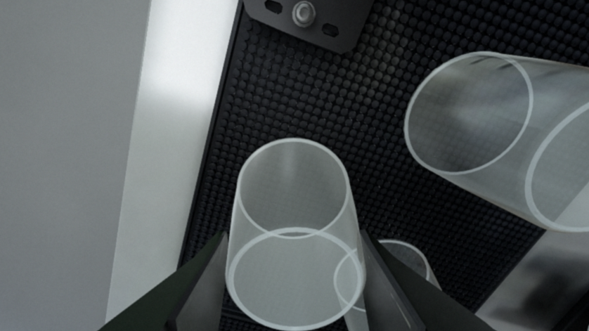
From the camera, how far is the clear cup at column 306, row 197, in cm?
From the viewpoint of this photo, the clear cup at column 306, row 197 is 12.8 cm away.
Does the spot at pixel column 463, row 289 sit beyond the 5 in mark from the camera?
Yep.
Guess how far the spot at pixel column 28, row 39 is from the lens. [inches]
Along the camera's viewing axis, the spot at pixel column 28, row 39 is 35.0 in out.
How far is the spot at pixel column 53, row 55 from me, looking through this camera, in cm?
The camera is separated from the spot at pixel column 53, row 55 by 91.0 cm.
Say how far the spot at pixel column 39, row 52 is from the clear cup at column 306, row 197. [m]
The Euclidean distance from the spot at pixel column 39, row 52 to the clear cup at column 306, row 197 measures 1.271 m.
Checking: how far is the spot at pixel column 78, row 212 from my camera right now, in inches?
Seen from the camera, the spot at pixel column 78, row 212 lies at a depth of 45.6 in.
